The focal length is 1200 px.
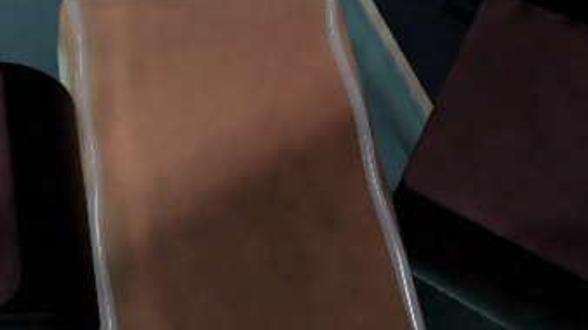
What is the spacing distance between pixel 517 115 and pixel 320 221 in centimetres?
1.9

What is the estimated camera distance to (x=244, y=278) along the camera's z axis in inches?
3.90

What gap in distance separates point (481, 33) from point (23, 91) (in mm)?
39

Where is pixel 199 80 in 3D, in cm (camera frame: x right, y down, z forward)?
(-0.9, -0.8, 10.9)

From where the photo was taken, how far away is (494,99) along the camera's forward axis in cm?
10.2

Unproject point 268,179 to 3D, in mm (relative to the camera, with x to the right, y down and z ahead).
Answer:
(-2, 1, 105)

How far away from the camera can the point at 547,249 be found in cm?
9.6

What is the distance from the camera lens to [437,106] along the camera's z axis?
0.10m

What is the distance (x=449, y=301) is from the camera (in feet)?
0.47

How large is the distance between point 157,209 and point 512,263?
3.0cm

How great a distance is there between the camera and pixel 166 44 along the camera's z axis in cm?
11.1

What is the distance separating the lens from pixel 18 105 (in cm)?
9.8

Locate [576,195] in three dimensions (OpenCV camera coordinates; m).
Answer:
(0.022, 0.002, 0.096)

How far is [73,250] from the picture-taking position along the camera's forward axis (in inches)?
3.72

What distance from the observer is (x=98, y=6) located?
112 millimetres
